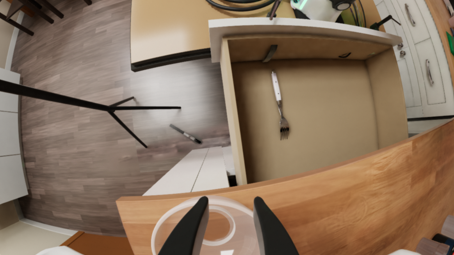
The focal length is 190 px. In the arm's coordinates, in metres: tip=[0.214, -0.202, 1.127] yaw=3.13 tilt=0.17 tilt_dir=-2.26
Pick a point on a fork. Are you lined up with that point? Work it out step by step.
Fork: pixel (278, 96)
Where the gripper would land: (217, 139)
Gap right in the picture ≈ 0.156 m
Gap up in the picture ≈ 0.157 m
Picture right, in the arm's axes = (cos(yaw), sin(yaw)) = (cos(3.13), sin(3.13)) = (-1.000, 0.012)
Picture up, in the arm's axes = (-sin(yaw), cos(yaw)) = (-0.012, -1.000)
Move = gap right × picture right + gap up × picture up = 0.156 × (-1.000, 0.012) + 0.157 × (-0.012, -1.000) = (-0.158, -0.155) m
New position = tip + move = (0.214, -0.202) + (-0.158, -0.155) = (0.056, -0.357) m
Length of the move = √((-0.158)² + (-0.155)²) = 0.221 m
Lined up (within 0.02 m)? 0.221 ≥ 0.02, so no
